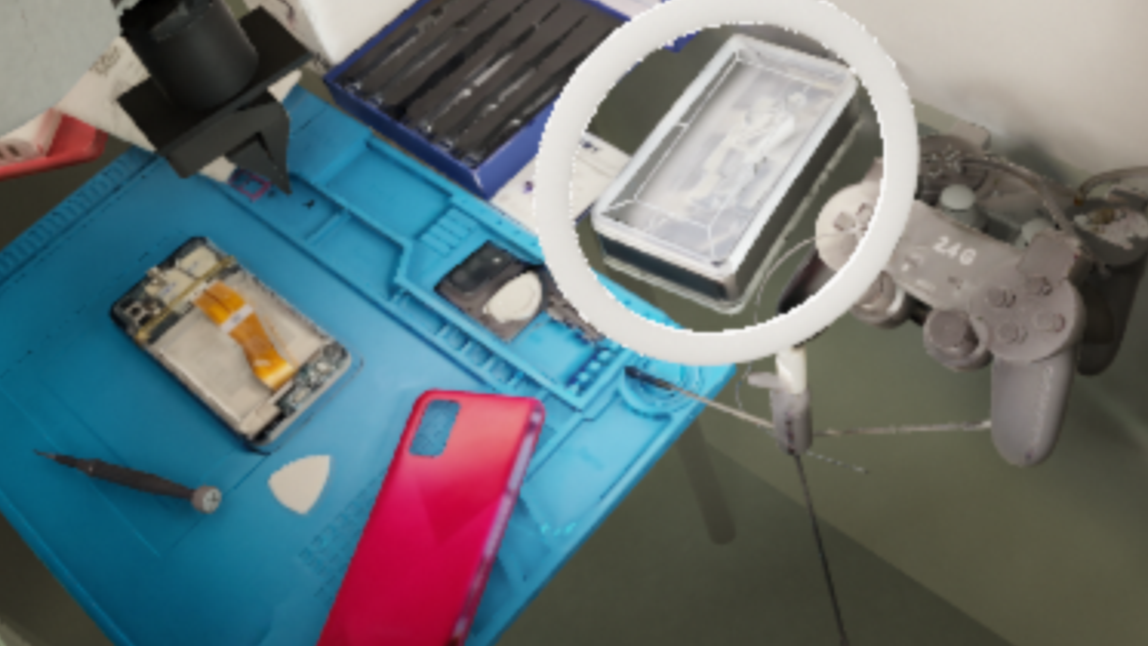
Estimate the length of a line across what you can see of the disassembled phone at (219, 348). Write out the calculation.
Actual span ≈ 7.2 cm
Endpoints: (188, 384), (272, 289)
Apparent span = sqrt((272 - 188)^2 + (384 - 289)^2) = 127 px
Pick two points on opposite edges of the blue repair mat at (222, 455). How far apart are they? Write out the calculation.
Actual span ≈ 31.0 cm
Endpoints: (85, 611), (459, 187)
Apparent span = sqrt((459 - 85)^2 + (611 - 187)^2) = 565 px
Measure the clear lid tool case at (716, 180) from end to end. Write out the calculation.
Actual span ≈ 16.2 cm
Endpoints: (651, 282), (800, 52)
Apparent span = sqrt((800 - 651)^2 + (282 - 52)^2) = 274 px
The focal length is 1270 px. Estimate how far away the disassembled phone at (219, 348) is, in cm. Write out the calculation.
Distance from the camera = focal length * actual span / apparent span = 1270 * 7.2 / 127 = 72.0 cm
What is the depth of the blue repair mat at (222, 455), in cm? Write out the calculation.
Distance from the camera = focal length * actual span / apparent span = 1270 * 31.0 / 565 = 69.7 cm
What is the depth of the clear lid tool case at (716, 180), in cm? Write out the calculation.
Distance from the camera = focal length * actual span / apparent span = 1270 * 16.2 / 274 = 75.1 cm
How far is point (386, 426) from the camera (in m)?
0.685
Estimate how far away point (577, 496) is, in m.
0.633
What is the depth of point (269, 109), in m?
0.740
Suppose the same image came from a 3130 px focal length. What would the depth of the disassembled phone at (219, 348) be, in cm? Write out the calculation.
Distance from the camera = focal length * actual span / apparent span = 3130 * 7.2 / 127 = 177.4 cm
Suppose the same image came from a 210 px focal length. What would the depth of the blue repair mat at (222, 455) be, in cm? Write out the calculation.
Distance from the camera = focal length * actual span / apparent span = 210 * 31.0 / 565 = 11.5 cm
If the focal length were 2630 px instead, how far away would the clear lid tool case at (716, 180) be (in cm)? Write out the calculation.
Distance from the camera = focal length * actual span / apparent span = 2630 * 16.2 / 274 = 155.5 cm
